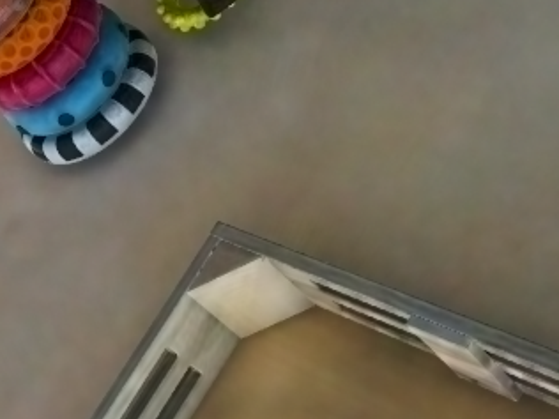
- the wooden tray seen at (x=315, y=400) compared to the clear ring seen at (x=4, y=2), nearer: The wooden tray
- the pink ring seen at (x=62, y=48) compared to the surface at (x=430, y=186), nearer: The surface at (x=430, y=186)
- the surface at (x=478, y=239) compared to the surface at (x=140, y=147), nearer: The surface at (x=478, y=239)
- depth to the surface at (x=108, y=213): 780 millimetres
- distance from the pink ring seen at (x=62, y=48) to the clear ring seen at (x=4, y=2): 46 millimetres
